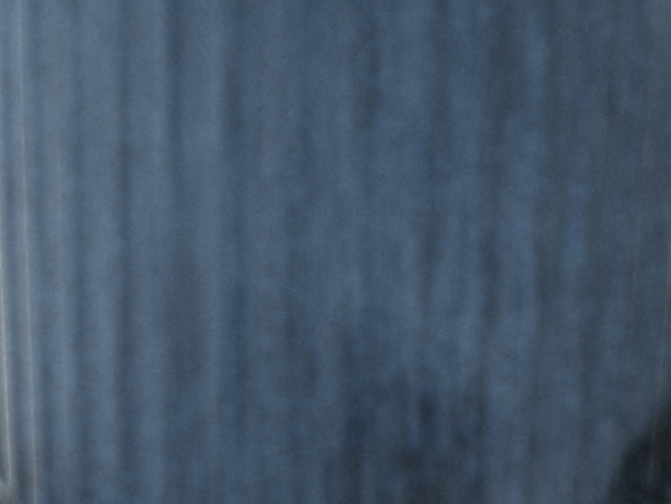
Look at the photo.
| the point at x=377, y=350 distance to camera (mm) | 47 |
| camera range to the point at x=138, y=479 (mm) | 52 |
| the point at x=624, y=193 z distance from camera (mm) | 48 |
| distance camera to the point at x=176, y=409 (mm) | 49 |
